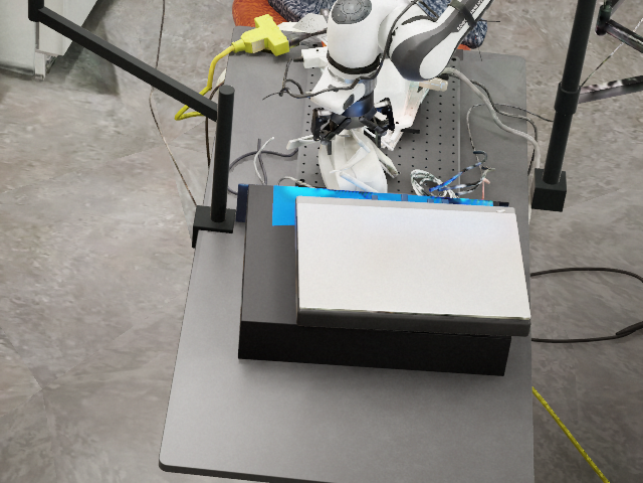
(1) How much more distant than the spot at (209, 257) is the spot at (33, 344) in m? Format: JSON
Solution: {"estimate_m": 0.87}
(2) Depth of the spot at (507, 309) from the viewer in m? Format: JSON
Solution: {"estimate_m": 3.31}
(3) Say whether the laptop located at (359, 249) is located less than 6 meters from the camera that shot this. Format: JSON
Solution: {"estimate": true}
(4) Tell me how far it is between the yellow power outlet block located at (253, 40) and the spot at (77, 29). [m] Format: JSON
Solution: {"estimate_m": 0.50}
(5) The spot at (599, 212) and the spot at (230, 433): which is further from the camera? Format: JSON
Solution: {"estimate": "spot at (599, 212)"}
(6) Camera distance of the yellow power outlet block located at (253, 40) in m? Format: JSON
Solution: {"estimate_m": 3.99}
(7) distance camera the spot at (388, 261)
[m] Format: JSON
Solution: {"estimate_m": 3.38}
